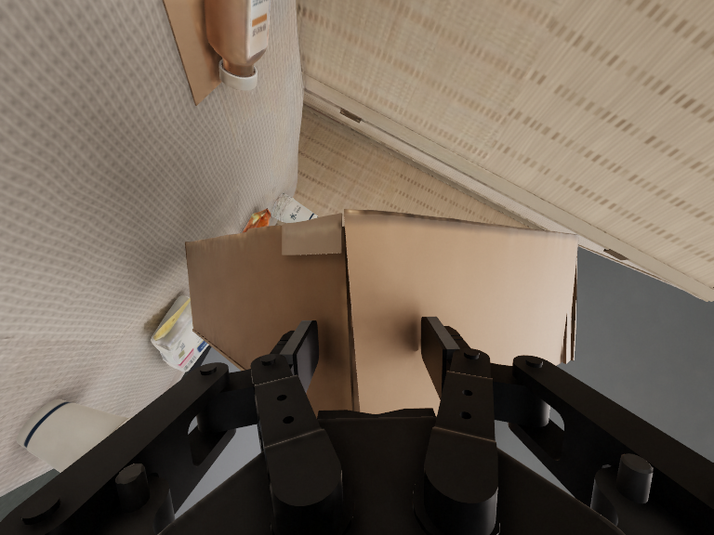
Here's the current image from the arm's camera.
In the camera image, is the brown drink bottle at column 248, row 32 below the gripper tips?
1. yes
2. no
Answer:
2
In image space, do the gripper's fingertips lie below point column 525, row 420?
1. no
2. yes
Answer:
1
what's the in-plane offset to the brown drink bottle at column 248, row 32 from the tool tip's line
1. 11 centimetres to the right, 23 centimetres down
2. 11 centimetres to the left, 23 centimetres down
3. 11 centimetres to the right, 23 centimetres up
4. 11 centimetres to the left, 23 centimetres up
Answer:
4
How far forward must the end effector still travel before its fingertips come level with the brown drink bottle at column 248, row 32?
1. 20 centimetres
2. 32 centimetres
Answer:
1
